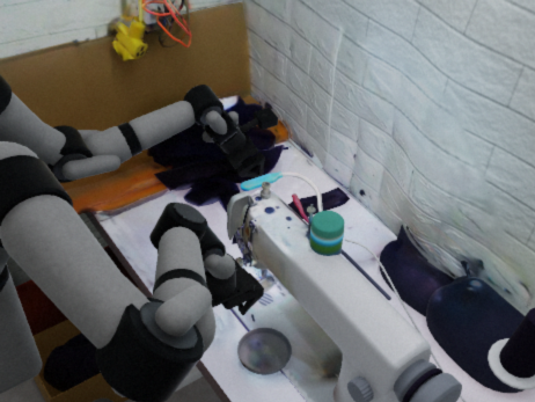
Question: I'm curious how wide the small grey dish located at (269, 353) is. In m, please. Round it. Just the number.
Answer: 0.10

Question: Let me know the depth of the yellow power socket located at (127, 43). In m, please. Round it. Just the number.
Answer: 1.42

Question: Tell me how far into the scene the handwheel located at (424, 401) sits, measured from the camera. In m, please. Round it. Just the number.
Answer: 0.92

